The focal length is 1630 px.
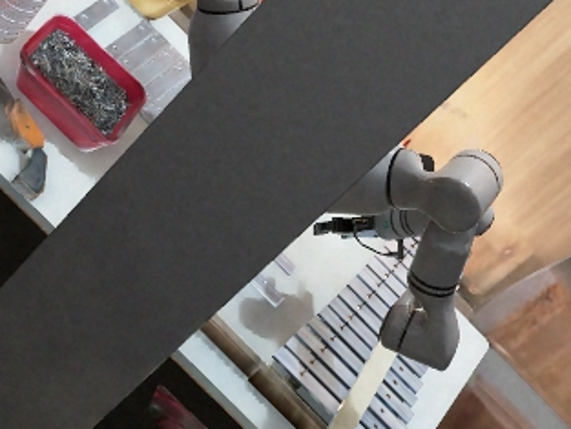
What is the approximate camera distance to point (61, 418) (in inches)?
90.25

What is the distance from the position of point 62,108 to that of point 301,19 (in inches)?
31.90

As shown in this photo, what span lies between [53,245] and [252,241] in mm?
294

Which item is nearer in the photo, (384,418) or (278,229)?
(278,229)

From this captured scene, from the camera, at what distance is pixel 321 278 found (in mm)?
2760

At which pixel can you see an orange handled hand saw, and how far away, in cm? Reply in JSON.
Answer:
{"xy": [0, 103], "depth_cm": 254.2}

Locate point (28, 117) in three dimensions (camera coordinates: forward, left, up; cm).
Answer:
(254.1, 39.4, 14.8)

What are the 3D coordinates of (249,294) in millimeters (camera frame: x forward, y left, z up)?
(2627, 59, -129)

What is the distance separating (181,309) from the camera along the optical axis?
210.9 cm

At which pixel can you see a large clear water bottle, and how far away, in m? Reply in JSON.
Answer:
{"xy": [2, 13], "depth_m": 2.572}

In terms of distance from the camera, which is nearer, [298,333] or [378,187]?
[378,187]

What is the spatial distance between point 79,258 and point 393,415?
686 mm

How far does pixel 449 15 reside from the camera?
1.76m

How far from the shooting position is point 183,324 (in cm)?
212.0

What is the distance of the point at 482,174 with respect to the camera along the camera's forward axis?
2.12 meters

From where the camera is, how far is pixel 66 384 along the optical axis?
2.26 metres

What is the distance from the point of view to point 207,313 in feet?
6.87

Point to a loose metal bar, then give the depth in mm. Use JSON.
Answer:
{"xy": [134, 35], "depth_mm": 2841}

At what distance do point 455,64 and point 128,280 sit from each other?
572 mm

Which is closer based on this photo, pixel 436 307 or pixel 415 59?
pixel 415 59
